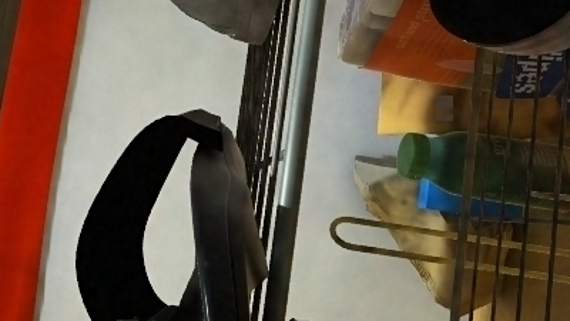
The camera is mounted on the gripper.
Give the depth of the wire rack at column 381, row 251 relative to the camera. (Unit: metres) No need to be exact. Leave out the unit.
0.56
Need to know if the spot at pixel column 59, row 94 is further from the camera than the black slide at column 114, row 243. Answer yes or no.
yes
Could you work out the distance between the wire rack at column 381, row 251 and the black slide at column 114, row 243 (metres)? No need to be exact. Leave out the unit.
0.30
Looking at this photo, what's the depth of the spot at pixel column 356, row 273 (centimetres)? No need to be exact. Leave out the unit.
93
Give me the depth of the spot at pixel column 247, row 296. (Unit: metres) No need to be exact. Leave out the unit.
0.17
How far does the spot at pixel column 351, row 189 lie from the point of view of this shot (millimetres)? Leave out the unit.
932
